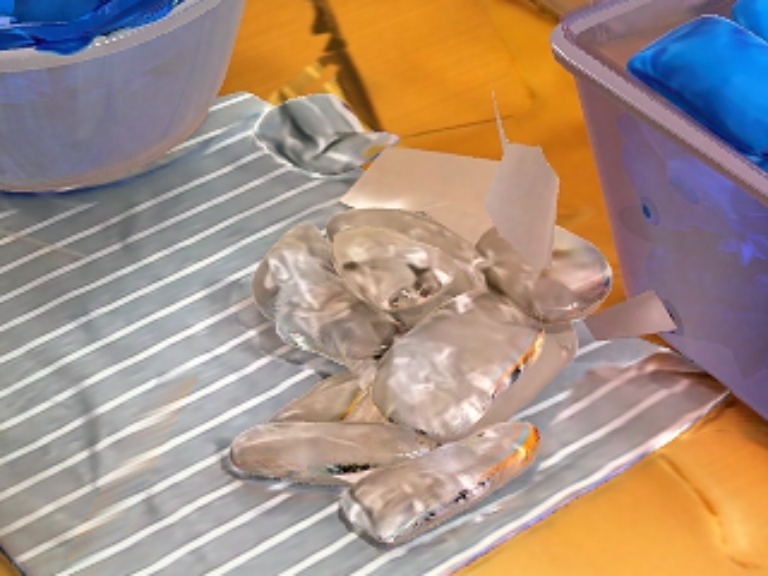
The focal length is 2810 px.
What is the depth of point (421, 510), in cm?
114.1
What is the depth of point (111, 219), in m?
1.352
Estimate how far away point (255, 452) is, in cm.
117.3
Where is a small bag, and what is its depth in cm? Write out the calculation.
Location: (301, 445)
Edge pixels: (228, 452), (427, 452)
Apparent size = 427 - 228 = 199 px
Real size: about 8.4 cm
Depth = focal length * real size / apparent size = 2810 * 8.4 / 199 = 118.6 cm
